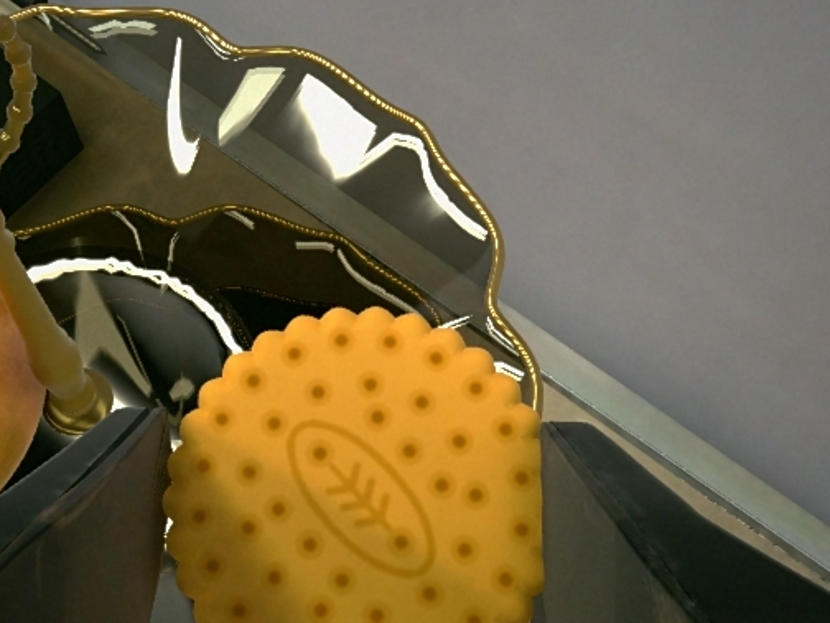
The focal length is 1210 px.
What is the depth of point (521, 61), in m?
0.390
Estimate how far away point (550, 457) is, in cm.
13.3
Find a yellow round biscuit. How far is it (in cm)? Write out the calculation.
Location: (356, 459)
Opposite edges: (172, 482), (540, 482)
Apparent span = 540 - 172 = 368 px
True span ≈ 4.3 cm
Distance = focal length * true span / apparent span = 1210 * 4.3 / 368 = 14.1 cm
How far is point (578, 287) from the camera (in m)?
0.471
